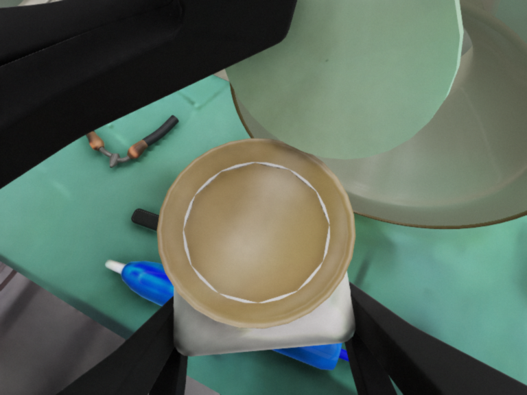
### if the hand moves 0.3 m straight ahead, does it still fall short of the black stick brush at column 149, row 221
Nope

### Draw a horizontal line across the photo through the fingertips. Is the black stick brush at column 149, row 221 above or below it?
Above

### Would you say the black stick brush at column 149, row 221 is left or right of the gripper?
Left

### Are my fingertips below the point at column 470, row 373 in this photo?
Nope

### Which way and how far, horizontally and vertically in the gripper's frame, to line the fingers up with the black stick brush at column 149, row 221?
Left: 0.081 m; down: 0.051 m

